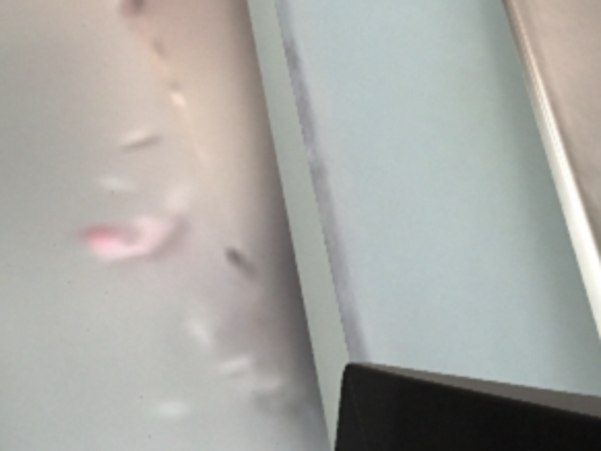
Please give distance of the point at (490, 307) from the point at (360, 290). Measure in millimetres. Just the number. 26
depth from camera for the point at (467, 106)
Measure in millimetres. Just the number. 210
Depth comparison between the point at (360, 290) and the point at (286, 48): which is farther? point at (286, 48)
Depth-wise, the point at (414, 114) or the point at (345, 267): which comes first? point at (345, 267)
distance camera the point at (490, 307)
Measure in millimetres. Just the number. 180
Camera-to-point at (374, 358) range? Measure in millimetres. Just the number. 168
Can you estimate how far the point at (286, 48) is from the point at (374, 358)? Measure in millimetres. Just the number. 84
